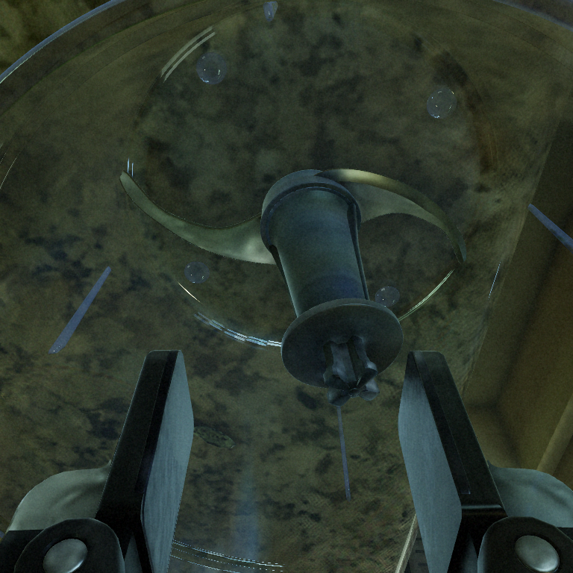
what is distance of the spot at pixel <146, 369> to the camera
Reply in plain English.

Relative to the camera, the spot at pixel <146, 369> sits at a depth of 10 centimetres.

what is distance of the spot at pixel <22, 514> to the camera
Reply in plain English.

Relative to the camera, the spot at pixel <22, 514> sits at a depth of 8 centimetres.

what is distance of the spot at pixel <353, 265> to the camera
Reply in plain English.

Relative to the camera, the spot at pixel <353, 265> sits at a depth of 14 centimetres.

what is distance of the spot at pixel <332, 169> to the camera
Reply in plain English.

Relative to the camera, the spot at pixel <332, 169> sits at a depth of 15 centimetres.

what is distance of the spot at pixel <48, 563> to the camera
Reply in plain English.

Relative to the camera, the spot at pixel <48, 563> sits at a depth of 6 centimetres.

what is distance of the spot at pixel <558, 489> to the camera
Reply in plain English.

Relative to the camera, the spot at pixel <558, 489> sits at a depth of 8 centimetres.

